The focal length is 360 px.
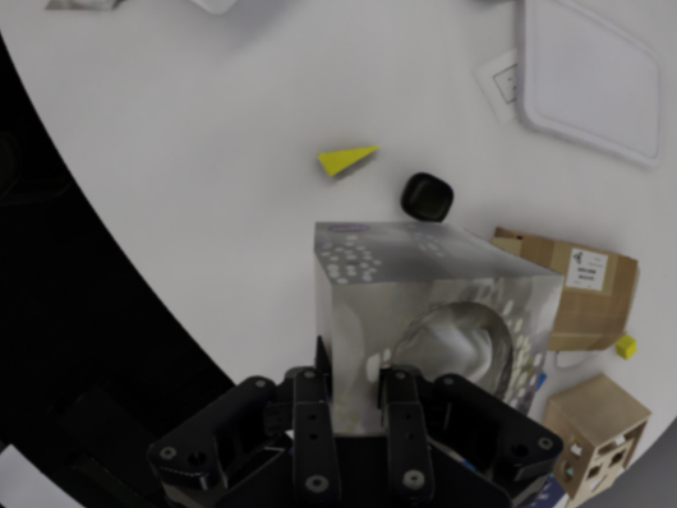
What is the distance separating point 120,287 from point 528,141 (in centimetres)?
126.9

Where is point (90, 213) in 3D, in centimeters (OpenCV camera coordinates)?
(-85.9, -14.3, 103.9)

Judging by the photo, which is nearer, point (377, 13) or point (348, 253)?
point (348, 253)

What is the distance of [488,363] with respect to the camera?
0.139 metres

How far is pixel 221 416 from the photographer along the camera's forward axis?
0.109 meters

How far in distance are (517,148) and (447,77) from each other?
12.4cm

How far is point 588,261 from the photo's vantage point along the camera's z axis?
393mm

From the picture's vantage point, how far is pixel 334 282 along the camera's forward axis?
13.7 cm

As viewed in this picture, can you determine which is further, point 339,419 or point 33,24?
point 33,24

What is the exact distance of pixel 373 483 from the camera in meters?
0.086

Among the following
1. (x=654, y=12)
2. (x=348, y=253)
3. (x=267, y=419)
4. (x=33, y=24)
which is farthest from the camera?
(x=654, y=12)

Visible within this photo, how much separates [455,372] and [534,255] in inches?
11.96

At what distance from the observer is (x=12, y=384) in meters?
1.152

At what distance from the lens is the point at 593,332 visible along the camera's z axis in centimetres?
41.0

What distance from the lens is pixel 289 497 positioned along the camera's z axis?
3.17 inches

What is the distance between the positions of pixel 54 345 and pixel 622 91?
187.1cm

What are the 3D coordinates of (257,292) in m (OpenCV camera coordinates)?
(-0.093, 0.044, 0.404)
